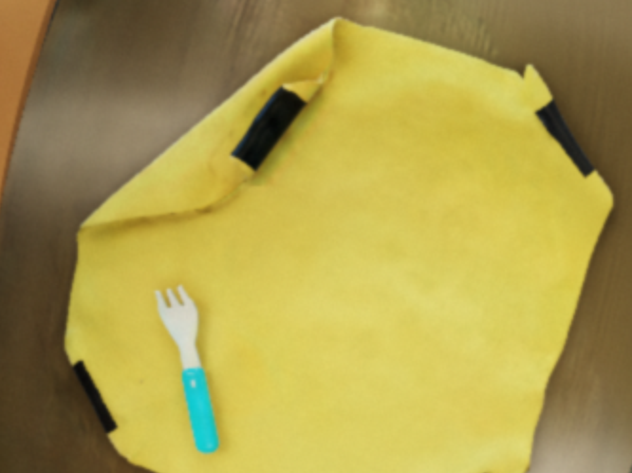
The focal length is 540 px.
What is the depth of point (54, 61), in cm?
30.0
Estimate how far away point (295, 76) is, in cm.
28.5
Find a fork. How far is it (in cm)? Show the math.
Position in the image: (192, 382)
Edge pixels: (173, 292), (213, 451)
Span in the image = sqrt((213 - 173)^2 + (451 - 292)^2) = 164 px
Real span ≈ 9.3 cm
Distance = focal length * real span / span in the image = 540 * 9.3 / 164 = 30.6 cm
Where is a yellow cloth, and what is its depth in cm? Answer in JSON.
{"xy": [403, 173], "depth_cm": 29.2}
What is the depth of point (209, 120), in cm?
28.8
